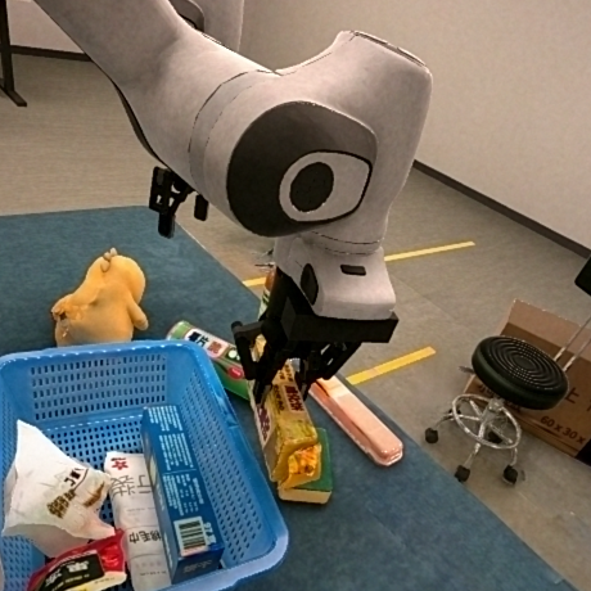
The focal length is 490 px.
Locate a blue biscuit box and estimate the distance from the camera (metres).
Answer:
(158, 437), 0.572 metres

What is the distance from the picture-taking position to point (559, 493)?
1755mm

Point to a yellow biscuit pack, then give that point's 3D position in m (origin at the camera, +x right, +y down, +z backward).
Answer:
(284, 459), at (-0.010, 0.158, -0.456)

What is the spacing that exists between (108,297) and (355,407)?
42.7cm

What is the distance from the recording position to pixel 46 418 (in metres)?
0.625

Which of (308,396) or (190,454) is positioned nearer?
(190,454)

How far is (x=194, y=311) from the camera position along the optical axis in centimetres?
92.7

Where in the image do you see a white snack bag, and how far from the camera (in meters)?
(52,510), 0.442 meters

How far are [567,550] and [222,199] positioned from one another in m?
1.807

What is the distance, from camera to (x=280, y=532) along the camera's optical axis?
0.470 metres

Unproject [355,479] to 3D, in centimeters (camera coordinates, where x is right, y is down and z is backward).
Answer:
(8.6, 26.5, -67.8)

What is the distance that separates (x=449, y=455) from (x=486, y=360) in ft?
1.490

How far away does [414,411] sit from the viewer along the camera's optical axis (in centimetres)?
195.4

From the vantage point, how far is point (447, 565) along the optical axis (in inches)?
23.50

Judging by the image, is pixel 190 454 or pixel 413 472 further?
pixel 413 472

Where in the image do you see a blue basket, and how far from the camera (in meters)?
(189, 357), 0.676 meters

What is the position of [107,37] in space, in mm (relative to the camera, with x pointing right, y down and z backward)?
(-114, -155, -307)

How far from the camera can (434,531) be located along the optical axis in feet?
2.087

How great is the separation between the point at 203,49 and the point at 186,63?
1.8 centimetres

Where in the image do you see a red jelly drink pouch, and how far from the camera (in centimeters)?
(55, 580), 41.8 centimeters

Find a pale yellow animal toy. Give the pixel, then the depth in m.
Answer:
[113, 317], 0.749 m

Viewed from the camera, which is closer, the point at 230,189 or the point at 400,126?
the point at 230,189

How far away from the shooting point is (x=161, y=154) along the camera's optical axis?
1.191ft
